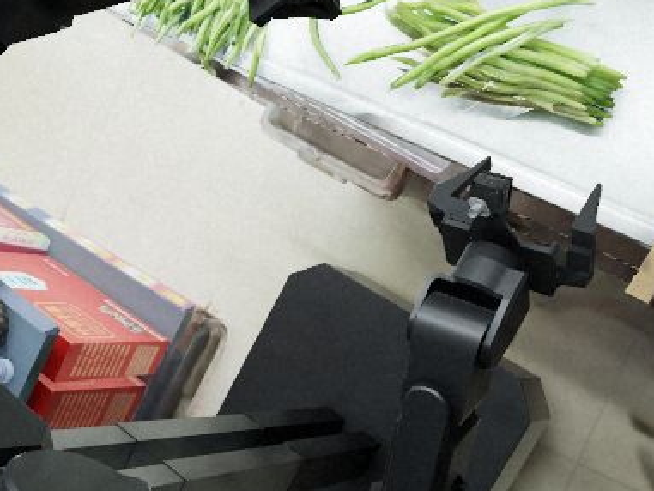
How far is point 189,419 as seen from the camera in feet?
4.126

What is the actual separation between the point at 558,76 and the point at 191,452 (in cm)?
75.6

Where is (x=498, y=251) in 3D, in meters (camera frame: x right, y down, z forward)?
(0.143, 0.006, 0.693)

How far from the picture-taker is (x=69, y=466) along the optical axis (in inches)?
25.29

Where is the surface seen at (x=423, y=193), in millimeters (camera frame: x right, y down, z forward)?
(187, -100, 1626)

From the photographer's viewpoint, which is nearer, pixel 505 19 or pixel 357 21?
pixel 505 19

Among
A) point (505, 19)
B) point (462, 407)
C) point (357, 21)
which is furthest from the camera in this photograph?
point (357, 21)

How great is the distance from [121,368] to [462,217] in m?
1.405

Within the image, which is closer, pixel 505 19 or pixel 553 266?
pixel 553 266

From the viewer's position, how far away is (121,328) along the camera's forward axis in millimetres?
1981

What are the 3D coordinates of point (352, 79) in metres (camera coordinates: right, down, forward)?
(0.030, -0.196, 1.003)

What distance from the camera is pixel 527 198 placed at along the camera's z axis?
1.234 m

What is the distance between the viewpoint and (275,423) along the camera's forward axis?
144.7cm

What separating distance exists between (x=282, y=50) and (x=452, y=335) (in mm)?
530

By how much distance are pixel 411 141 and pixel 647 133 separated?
25.1 centimetres

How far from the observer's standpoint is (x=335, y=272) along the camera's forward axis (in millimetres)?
1768

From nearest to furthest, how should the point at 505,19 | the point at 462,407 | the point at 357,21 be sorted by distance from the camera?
the point at 462,407
the point at 505,19
the point at 357,21

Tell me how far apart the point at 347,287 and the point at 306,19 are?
31.49 inches

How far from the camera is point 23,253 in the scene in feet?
7.264

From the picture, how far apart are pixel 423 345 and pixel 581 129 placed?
0.342 m

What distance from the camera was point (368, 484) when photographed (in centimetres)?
166.3

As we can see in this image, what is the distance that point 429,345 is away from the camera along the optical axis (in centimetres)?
67.0
